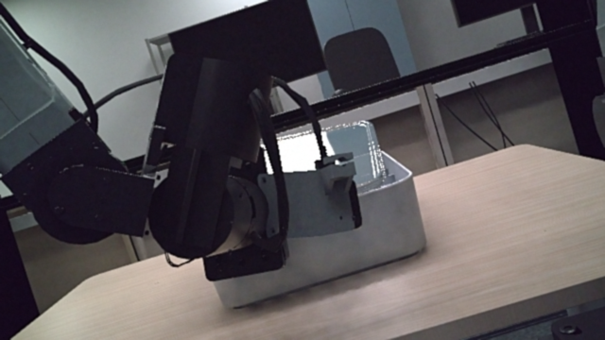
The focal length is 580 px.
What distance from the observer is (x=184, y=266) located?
0.88 meters

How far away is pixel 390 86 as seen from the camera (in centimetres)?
160.7

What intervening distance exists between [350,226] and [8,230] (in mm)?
1556

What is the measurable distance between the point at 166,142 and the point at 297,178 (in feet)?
0.40

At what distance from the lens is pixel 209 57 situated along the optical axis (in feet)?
7.97

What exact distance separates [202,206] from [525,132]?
6.365 ft

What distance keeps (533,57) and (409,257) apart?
1.65m

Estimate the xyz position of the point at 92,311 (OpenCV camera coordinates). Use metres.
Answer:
(-0.285, 0.192, 0.784)

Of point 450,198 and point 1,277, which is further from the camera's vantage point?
point 1,277

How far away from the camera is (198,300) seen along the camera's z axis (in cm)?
67.2

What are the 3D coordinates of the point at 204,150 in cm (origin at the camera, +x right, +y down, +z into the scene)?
(-6.1, -1.2, 35.9)

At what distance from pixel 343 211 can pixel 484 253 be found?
15.9 centimetres

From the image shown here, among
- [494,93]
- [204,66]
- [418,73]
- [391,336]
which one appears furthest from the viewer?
[494,93]

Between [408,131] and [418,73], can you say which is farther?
[408,131]

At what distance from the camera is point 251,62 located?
95.60 inches

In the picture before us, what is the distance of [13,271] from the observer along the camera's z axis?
5.754 ft

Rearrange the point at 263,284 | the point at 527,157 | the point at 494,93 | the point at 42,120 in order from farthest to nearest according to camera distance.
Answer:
1. the point at 494,93
2. the point at 527,157
3. the point at 263,284
4. the point at 42,120

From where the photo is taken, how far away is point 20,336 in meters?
0.77

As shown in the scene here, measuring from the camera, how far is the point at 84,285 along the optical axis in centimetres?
97.6

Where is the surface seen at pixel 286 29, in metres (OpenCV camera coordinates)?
(-0.065, -0.584, 2.408)

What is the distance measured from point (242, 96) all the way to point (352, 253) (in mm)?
263

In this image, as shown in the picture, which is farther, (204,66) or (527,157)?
(527,157)

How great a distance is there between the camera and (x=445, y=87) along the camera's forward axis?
6.626 ft
